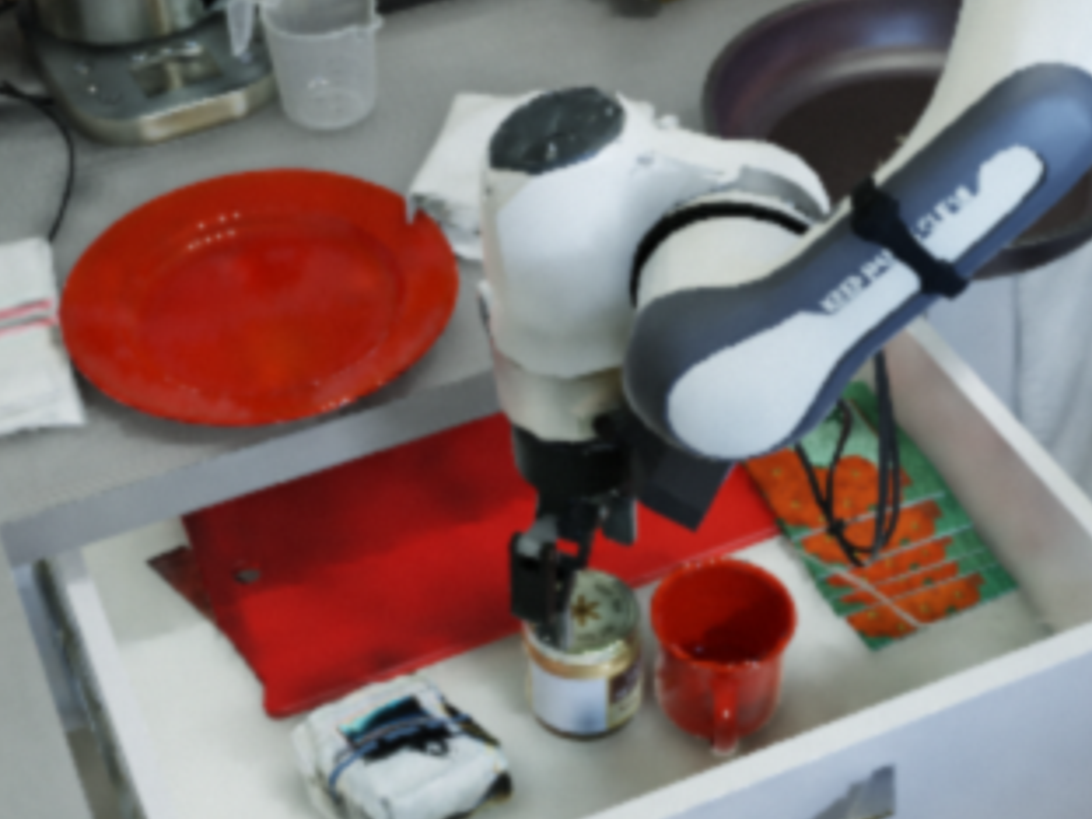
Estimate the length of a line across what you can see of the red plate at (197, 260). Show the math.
Real size ≈ 25.6 cm
Edges: (63, 297), (457, 297)
Apparent size = 457 − 63 = 394 px
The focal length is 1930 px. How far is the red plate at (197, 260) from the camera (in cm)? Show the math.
Depth = focal length × real size / apparent size = 1930 × 25.6 / 394 = 125.4 cm
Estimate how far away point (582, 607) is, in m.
1.20
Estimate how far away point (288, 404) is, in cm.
117.4
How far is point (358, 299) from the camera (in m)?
1.27
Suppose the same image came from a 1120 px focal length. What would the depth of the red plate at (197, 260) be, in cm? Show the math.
Depth = focal length × real size / apparent size = 1120 × 25.6 / 394 = 72.8 cm
